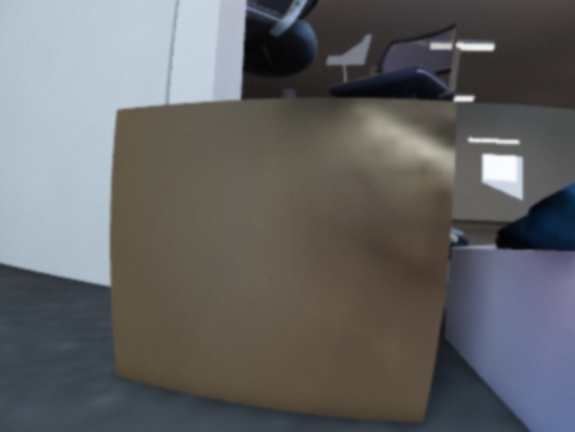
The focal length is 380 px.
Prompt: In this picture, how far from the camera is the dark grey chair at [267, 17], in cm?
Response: 99.6cm

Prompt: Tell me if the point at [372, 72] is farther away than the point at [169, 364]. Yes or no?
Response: Yes

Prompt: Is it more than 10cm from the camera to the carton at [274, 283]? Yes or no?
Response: Yes

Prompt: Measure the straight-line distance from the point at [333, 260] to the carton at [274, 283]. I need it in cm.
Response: 5.1cm

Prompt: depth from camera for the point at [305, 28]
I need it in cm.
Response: 106.6cm

